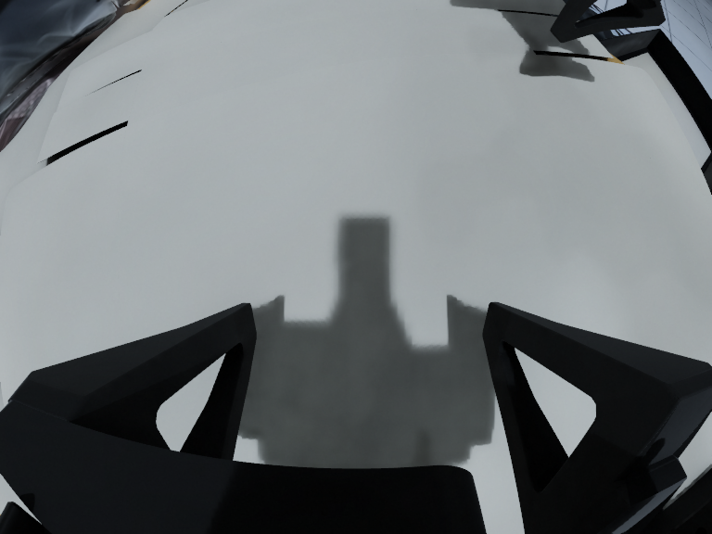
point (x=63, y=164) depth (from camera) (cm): 19.1
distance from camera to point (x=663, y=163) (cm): 19.1
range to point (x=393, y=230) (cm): 17.6
